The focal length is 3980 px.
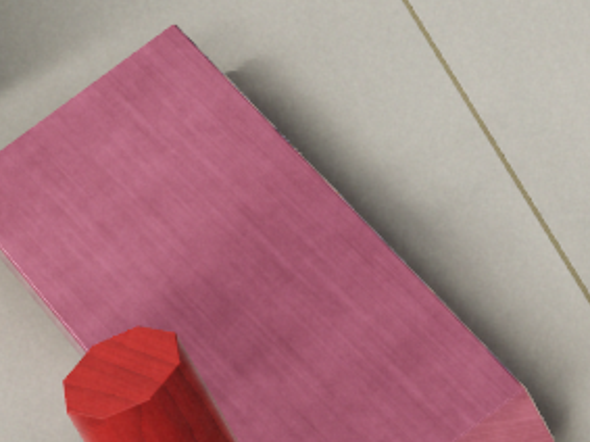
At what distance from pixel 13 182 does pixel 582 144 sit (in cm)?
14.2

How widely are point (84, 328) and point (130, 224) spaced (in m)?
0.031

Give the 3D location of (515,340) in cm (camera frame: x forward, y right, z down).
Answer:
(91.7, 5.1, 2.8)

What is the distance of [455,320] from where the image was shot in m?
0.897

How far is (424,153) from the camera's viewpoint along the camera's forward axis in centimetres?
96.7

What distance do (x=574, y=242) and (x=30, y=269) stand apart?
0.133 metres

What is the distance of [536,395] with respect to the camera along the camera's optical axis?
35.58 inches

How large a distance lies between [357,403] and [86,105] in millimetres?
137

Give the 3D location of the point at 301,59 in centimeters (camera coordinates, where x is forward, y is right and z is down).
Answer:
(100.4, 0.2, -4.1)

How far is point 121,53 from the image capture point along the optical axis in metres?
1.031

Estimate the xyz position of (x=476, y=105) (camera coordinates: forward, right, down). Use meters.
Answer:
(0.970, 0.044, -0.028)

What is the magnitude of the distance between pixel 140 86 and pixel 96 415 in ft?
1.413

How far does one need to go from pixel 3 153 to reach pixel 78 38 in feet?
0.204

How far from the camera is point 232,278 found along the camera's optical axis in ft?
3.057

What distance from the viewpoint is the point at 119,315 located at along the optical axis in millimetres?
938

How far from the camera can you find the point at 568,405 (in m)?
0.898

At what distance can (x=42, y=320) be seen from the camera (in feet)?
3.214

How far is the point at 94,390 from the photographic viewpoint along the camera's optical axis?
0.565 metres
